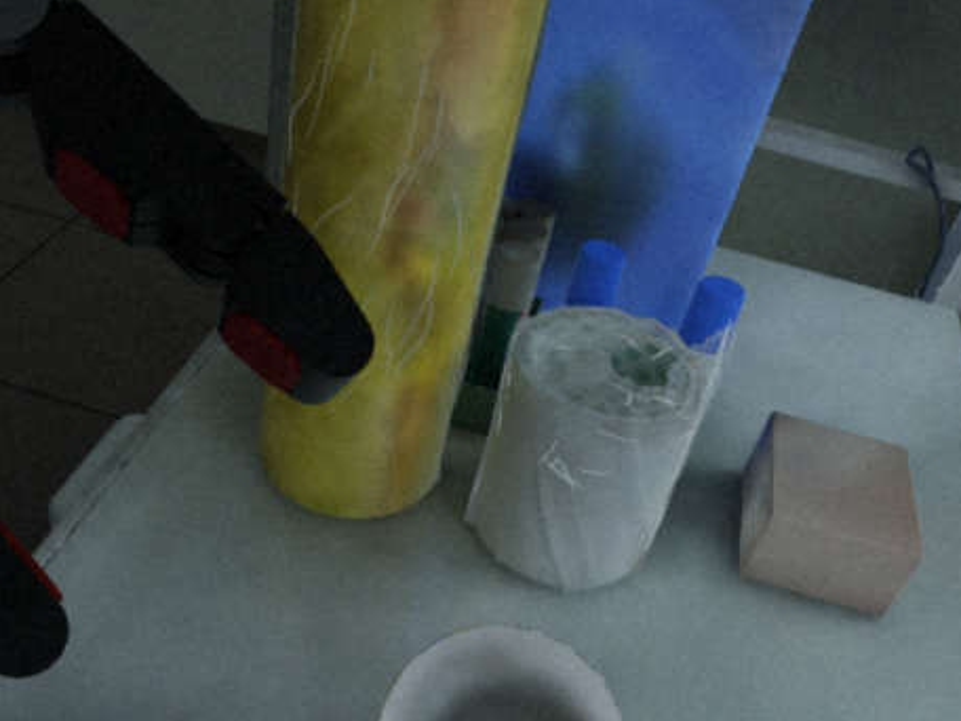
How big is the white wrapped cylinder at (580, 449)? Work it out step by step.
True size ≈ 13.5 cm
Opposite edges: (531, 577), (632, 316)
Apparent size = √((632 − 531)² + (577 − 316)²) = 280 px
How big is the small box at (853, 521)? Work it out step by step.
True size ≈ 9.9 cm
Opposite edges: (741, 489), (920, 540)
Apparent size = √((920 − 741)² + (540 − 489)²) = 186 px
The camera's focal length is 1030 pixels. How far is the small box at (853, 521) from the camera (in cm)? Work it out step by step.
Depth = focal length × true size / apparent size = 1030 × 9.9 / 186 = 54.8 cm
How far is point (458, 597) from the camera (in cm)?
49.7
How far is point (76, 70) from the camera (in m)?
0.314
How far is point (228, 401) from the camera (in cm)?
57.7
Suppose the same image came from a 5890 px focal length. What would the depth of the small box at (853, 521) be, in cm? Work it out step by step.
Depth = focal length × true size / apparent size = 5890 × 9.9 / 186 = 313.5 cm
